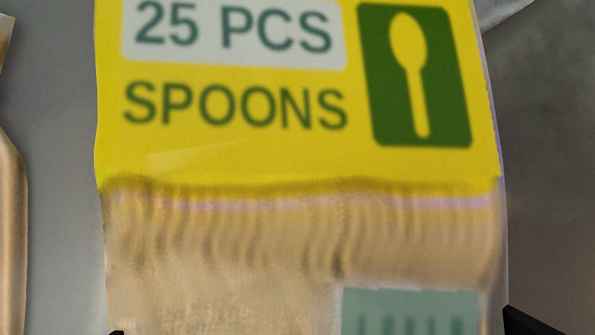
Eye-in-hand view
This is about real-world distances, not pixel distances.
Q: Length of the straight line joining the spot at pixel (x=496, y=143) and the spot at pixel (x=446, y=19)?
A: The actual distance between the spot at pixel (x=496, y=143) and the spot at pixel (x=446, y=19) is close to 3.6 cm.
Q: Calculate the distance from the spot at pixel (x=320, y=240) to the spot at pixel (x=393, y=232).
A: The spot at pixel (x=320, y=240) and the spot at pixel (x=393, y=232) are 1.7 cm apart.
Q: Is distance camera to the spot at pixel (x=320, y=240) smaller than 20 cm?
A: Yes.
Q: Has the spot at pixel (x=393, y=232) got more than 7 cm of space between it and the camera?
A: Yes.
Q: What's the camera's distance to the spot at pixel (x=473, y=147)?
A: Along the camera's viewing axis, the spot at pixel (x=473, y=147) is 10.6 cm out.
Q: what is distance of the spot at pixel (x=469, y=241) to the camera
A: From the viewpoint of this photo, the spot at pixel (x=469, y=241) is 9.9 cm away.
Q: If I'm looking through this camera, how far away is the spot at pixel (x=446, y=19)?
A: In this image, the depth of the spot at pixel (x=446, y=19) is roughly 11.3 cm.
